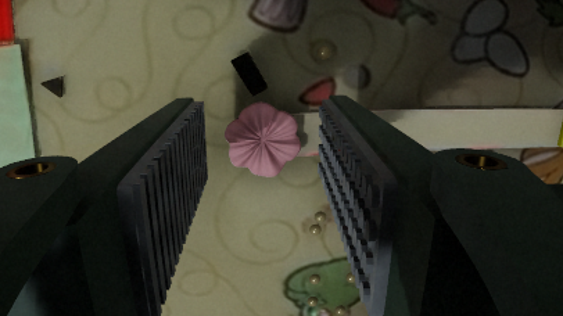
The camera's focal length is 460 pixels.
**Question:** From the jaws, how far left or right is the small black block located at 248,64, in centimetres?
**Answer:** Left: 0.4 centimetres

